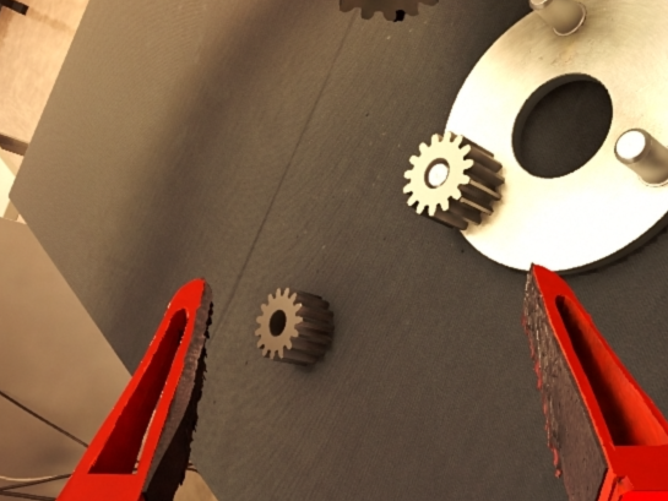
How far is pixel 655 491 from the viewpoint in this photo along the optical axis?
4.27 inches

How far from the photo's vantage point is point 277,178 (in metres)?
0.487

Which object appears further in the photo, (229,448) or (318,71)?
(318,71)

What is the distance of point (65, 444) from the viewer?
1.389 m

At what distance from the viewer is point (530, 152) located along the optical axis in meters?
0.335

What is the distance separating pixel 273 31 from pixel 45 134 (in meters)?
0.463

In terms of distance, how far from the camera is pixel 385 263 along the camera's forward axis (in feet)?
1.275

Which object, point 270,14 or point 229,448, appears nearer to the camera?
point 229,448

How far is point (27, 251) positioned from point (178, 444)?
3.871 ft

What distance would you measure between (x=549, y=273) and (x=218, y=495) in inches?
13.50

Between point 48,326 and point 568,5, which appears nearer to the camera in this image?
point 568,5

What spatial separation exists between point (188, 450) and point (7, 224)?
3.786 ft

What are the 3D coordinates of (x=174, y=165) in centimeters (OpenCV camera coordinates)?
(-13.6, -7.3, 60.6)

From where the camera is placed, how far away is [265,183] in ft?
1.629

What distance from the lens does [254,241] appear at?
48.8cm

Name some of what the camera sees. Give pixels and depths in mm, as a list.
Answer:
- silver planetary gear (452, 208): 321 mm
- silver carrier plate (651, 132): 283 mm

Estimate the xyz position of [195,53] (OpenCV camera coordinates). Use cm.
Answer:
(-12.4, -17.7, 63.2)

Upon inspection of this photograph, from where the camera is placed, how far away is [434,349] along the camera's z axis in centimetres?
34.8
